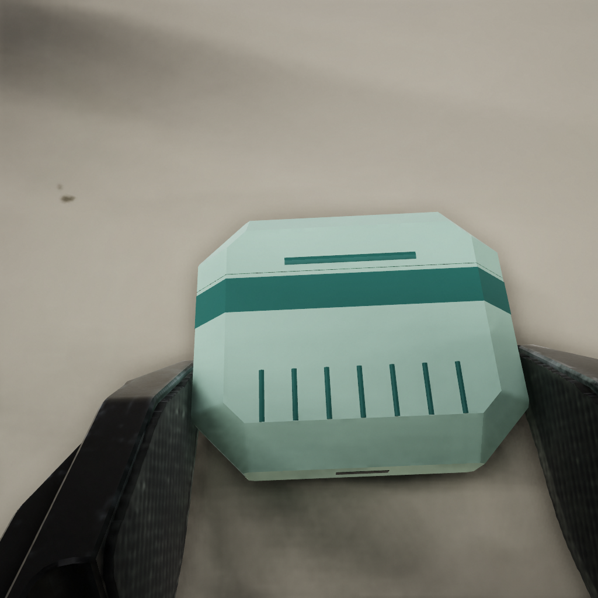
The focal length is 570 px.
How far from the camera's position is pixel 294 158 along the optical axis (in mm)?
136

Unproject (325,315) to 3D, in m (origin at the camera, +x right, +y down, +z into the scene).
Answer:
(0.004, 0.003, 0.091)

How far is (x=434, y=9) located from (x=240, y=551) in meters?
0.145

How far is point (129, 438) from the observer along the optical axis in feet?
0.223

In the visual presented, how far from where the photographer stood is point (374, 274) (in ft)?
0.308

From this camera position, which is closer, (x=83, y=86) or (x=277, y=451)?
(x=277, y=451)

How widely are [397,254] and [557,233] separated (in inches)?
1.97

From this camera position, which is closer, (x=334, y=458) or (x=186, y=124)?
(x=334, y=458)

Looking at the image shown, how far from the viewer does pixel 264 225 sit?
0.102m

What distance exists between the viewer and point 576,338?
0.372 ft

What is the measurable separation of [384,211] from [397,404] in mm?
57

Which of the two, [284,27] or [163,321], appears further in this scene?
[284,27]

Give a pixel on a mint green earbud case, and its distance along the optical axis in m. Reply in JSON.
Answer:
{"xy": [378, 329], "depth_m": 0.090}

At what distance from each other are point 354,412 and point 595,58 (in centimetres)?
12.2

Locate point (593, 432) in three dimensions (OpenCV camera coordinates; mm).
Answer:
(38, 17, 73)

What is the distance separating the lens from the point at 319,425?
0.084 metres

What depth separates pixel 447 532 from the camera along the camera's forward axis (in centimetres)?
9.9

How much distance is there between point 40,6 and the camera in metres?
0.163
